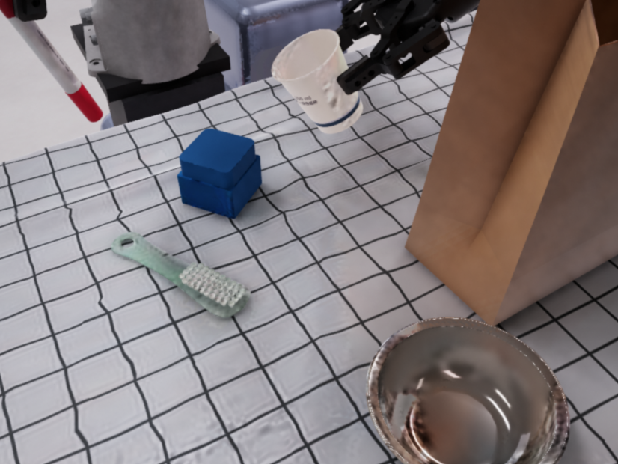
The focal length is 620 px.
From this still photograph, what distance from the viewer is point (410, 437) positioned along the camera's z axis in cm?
45.5

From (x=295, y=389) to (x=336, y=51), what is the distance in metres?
0.313

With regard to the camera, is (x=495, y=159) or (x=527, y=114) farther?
(x=495, y=159)

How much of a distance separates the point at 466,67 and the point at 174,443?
1.118 feet

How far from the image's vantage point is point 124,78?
79.2cm

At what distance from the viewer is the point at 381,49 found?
58.4cm

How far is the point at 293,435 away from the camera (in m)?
0.457

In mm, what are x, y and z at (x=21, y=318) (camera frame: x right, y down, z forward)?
(-252, 76, 536)

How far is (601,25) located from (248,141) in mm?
333

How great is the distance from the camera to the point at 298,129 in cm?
72.8

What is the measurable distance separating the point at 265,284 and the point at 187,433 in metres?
0.156

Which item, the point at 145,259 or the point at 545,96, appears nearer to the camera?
the point at 545,96

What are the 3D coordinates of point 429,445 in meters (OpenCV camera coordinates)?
(0.086, 0.153, 0.451)

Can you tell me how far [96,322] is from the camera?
0.533 m

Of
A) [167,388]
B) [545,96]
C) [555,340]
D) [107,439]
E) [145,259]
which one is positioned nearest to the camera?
[545,96]

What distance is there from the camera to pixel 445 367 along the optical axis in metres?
0.489

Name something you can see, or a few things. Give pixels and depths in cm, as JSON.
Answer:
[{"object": "silver metal bowl", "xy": [450, 432], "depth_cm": 45.9}, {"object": "light green brush", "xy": [194, 280], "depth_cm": 55.0}, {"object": "white paper cup", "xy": [318, 63], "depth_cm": 65.4}, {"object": "small blue box", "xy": [212, 168], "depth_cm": 59.3}]

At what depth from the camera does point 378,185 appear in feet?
2.181
